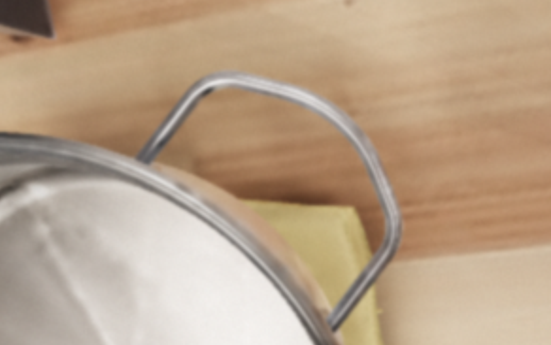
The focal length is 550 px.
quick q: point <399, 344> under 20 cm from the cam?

Yes

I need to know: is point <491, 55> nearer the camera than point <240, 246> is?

No

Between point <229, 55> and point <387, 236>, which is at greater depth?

point <229, 55>

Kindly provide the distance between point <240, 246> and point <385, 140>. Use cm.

6.2

